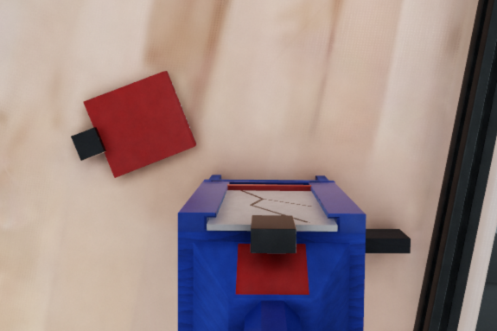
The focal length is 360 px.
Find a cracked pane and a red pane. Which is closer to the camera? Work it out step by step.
Cracked pane: at (283, 212), depth: about 17.5 cm
Red pane: at (130, 114), depth: about 25.2 cm
Comparison: 17.5 < 25.2
Closer to the camera: cracked pane
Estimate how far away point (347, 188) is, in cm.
26.1
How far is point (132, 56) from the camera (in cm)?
25.6
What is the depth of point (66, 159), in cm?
25.8
